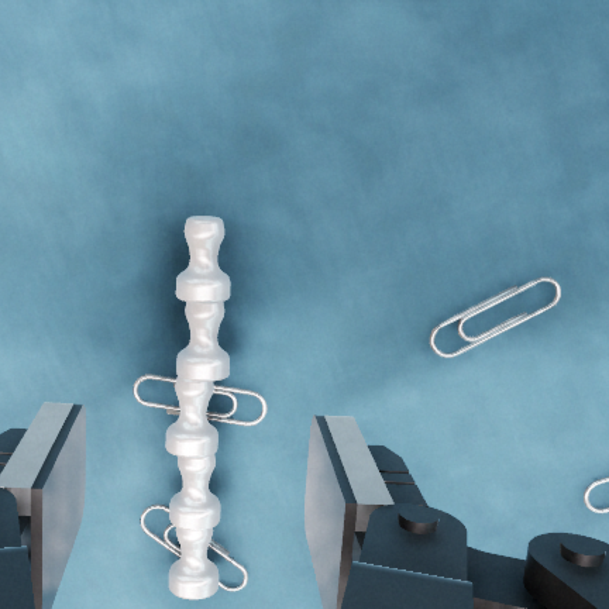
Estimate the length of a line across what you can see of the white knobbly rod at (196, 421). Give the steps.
True span ≈ 7.9 cm
Endpoints: (187, 598), (207, 215)
Apparent span = √((207 - 187)² + (598 - 215)²) = 384 px
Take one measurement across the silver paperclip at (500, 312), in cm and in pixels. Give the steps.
True span ≈ 2.8 cm
Endpoints: (431, 347), (558, 284)
Apparent span = √((558 - 431)² + (347 - 284)²) = 142 px
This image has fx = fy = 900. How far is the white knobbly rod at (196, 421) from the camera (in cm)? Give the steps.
Depth = focal length · true span / apparent span = 900 · 7.9 / 384 = 18.5 cm
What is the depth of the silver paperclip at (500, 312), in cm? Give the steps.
Depth = focal length · true span / apparent span = 900 · 2.8 / 142 = 17.7 cm
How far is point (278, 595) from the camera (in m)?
0.20
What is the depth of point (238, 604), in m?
0.20
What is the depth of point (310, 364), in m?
0.19
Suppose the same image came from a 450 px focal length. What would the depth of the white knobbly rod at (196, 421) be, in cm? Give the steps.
Depth = focal length · true span / apparent span = 450 · 7.9 / 384 = 9.3 cm
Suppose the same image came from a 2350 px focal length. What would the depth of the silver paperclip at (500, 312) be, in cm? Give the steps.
Depth = focal length · true span / apparent span = 2350 · 2.8 / 142 = 46.3 cm
